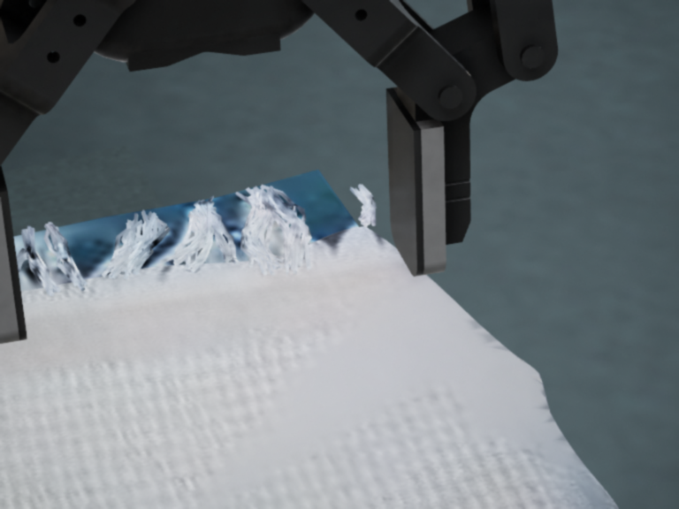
From the lens, the spot at pixel (455, 421) is about one hundred centimetres away.
The distance from the camera to the spot at pixel (245, 278) is one hundred eight centimetres.
The image puts the spot at pixel (348, 6) at a depth of forty-two centimetres.
